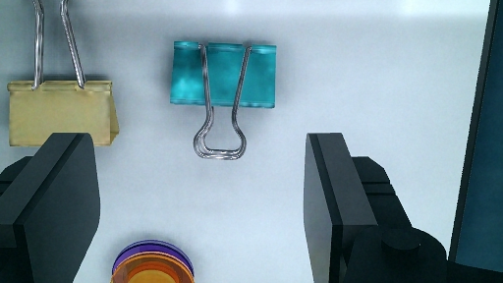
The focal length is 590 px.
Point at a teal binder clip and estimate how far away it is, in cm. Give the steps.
Pixel: (229, 63)
Endpoints: (170, 99), (275, 103)
Span in pixels = √((275 - 170)² + (103 - 99)²) = 105 px
Real span ≈ 3.2 cm
Distance = focal length · real span / span in pixels = 590 · 3.2 / 105 = 18.0 cm
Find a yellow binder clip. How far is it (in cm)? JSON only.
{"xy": [70, 110], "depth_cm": 18.6}
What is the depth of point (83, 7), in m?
0.182
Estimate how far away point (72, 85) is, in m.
0.184
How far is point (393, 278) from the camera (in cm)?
7.2
